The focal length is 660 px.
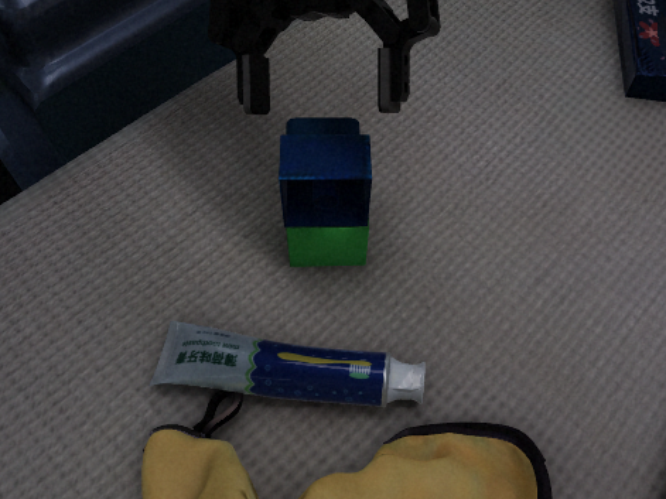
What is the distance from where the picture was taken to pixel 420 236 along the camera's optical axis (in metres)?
0.57

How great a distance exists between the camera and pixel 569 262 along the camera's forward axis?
1.836 feet

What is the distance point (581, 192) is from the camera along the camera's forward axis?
0.59m

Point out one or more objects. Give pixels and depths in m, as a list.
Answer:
- dark blue box (665,58): 0.622 m
- blue green block (334,184): 0.472 m
- toothpaste tube (194,365): 0.492 m

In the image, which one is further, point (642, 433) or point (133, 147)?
point (133, 147)

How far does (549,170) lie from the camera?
23.77 inches

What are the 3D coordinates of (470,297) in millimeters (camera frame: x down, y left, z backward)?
(37, -114, -545)

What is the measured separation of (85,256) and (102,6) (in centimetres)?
32.4

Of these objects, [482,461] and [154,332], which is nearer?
[482,461]

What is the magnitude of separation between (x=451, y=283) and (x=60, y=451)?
312 millimetres

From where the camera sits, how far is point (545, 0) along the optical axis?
0.71 meters

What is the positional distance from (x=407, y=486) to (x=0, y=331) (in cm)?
32.4

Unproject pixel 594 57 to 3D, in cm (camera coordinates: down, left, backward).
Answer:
(-20.6, -28.0, -67.1)

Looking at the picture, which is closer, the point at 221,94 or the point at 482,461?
the point at 482,461

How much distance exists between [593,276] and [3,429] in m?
0.46

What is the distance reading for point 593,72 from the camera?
661mm

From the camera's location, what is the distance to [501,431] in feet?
1.56

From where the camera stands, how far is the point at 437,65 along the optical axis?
2.175 ft
